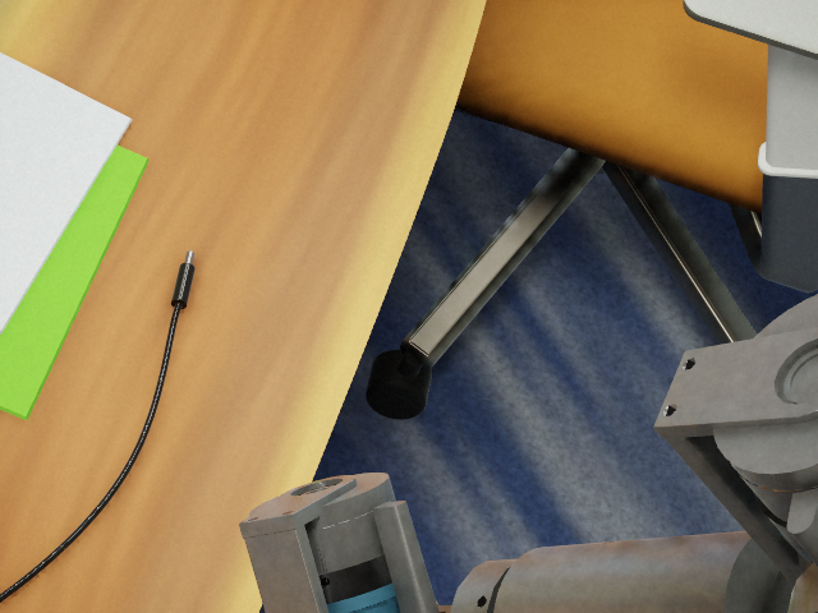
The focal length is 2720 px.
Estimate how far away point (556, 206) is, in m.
2.535
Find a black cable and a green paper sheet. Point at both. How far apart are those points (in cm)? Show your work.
Black cable: at (185, 280), depth ≈ 161.4 cm
Green paper sheet: at (93, 231), depth ≈ 162.2 cm
Gap in the image plane ≈ 6.3 cm
Depth gap = 162.2 − 161.4 = 0.8 cm
Straight-line distance = √(gap in the image plane² + depth gap²) = √(6.3² + 0.8²) = 6.4 cm
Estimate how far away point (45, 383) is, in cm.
155.4
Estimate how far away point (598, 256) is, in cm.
268.4
